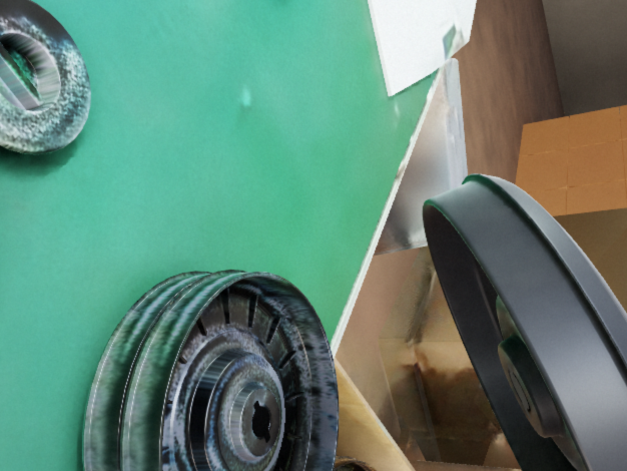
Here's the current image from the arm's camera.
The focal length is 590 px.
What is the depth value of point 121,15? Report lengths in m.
Approximately 0.28 m
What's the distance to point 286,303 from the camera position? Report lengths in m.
Approximately 0.31 m
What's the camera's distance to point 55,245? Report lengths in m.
Approximately 0.24 m
